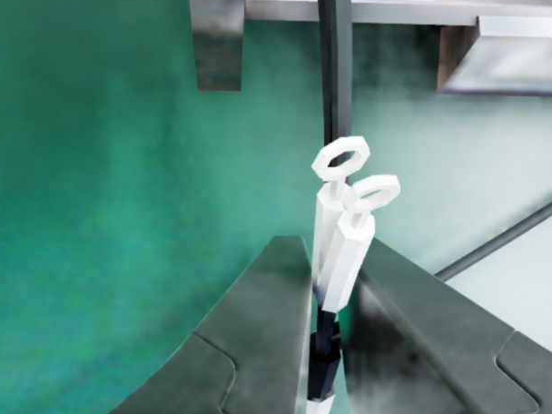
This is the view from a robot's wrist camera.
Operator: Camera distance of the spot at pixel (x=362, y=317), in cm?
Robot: 9.5 cm
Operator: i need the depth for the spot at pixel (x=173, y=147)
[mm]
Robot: 125 mm
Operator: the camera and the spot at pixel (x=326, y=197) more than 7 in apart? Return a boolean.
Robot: False
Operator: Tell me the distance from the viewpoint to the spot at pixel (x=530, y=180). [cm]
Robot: 12.8 cm
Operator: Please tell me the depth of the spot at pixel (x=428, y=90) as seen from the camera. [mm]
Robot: 125 mm
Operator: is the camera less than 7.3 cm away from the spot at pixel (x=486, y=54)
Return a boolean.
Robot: False
